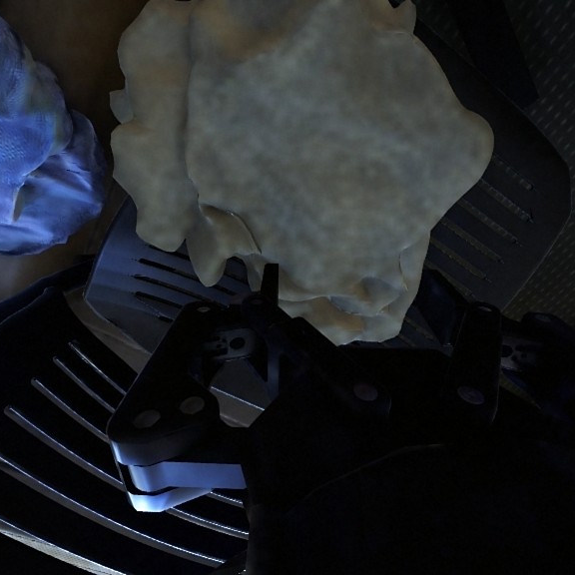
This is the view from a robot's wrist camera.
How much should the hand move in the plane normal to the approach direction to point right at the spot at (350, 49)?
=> Right: 5 millimeters and up: 112 millimeters.
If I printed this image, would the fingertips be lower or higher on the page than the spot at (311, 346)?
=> Higher.
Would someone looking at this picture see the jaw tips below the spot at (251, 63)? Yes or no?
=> Yes.
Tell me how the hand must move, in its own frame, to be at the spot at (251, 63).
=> Left: 54 millimeters, up: 105 millimeters and forward: 73 millimeters.
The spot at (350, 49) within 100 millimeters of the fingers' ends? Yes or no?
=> No.
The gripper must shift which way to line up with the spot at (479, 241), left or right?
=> Right.
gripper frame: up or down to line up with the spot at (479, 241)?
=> Down.
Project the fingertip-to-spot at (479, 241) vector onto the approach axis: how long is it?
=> 203 millimeters.
